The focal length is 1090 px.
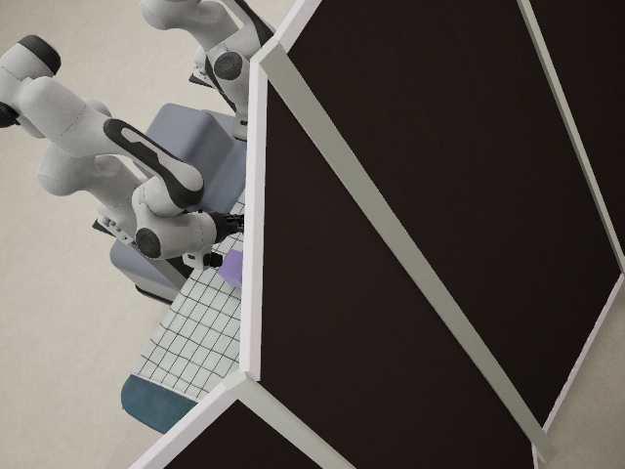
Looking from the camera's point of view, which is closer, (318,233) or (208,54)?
(318,233)

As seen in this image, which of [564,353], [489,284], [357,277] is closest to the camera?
[357,277]

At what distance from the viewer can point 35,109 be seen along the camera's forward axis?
222.8cm

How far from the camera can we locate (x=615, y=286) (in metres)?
2.863

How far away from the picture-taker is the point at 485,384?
94.73 inches

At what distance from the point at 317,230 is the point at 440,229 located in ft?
1.627

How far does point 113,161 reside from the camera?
2.693 m

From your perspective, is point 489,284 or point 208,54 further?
point 208,54

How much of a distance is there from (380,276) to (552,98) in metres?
0.653

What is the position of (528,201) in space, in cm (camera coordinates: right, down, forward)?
(45.8, -6.9, 230.4)

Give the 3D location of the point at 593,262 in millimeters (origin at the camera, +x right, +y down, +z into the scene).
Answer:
(696, 69, 2697)

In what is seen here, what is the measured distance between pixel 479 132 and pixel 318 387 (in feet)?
2.513

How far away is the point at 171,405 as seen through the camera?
100.39 inches

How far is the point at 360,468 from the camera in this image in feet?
5.095

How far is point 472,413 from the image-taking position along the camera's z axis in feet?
7.324

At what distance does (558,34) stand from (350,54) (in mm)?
732

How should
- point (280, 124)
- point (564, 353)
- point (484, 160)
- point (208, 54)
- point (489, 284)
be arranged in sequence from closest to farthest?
point (280, 124) < point (484, 160) < point (489, 284) < point (208, 54) < point (564, 353)

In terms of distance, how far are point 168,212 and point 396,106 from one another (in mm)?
726

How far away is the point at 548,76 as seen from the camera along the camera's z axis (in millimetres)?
2194

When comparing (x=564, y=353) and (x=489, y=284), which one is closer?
(x=489, y=284)

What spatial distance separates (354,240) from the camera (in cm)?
175.6

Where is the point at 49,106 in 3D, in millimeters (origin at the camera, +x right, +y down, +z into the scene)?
(-539, -263, 2226)

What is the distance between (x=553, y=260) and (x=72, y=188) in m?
1.135
